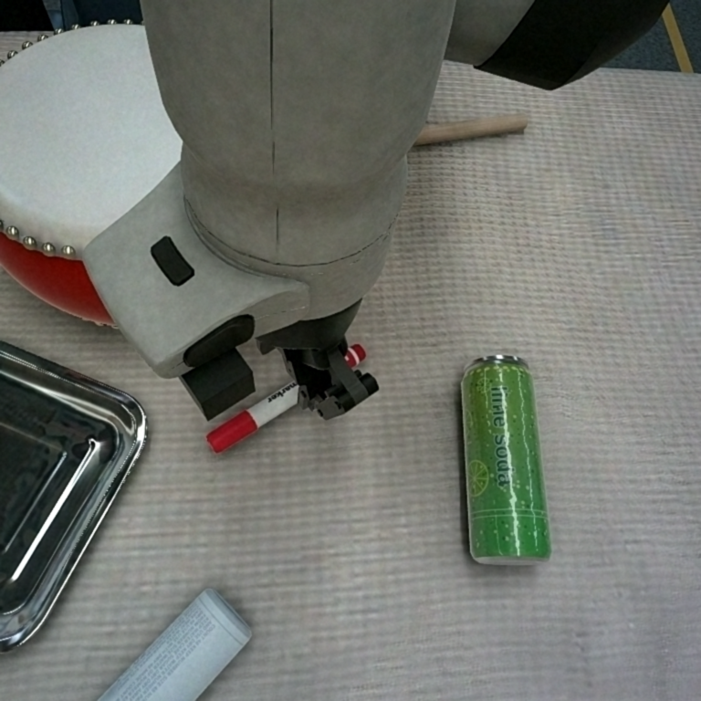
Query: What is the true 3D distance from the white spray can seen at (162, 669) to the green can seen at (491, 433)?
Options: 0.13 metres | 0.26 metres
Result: 0.26 metres
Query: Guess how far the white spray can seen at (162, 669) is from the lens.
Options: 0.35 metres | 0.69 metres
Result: 0.35 metres
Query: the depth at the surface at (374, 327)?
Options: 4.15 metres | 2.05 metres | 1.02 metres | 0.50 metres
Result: 0.50 metres
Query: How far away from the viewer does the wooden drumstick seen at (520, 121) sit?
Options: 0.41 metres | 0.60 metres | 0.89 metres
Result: 0.60 metres
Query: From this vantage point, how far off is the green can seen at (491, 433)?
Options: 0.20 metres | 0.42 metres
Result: 0.42 metres
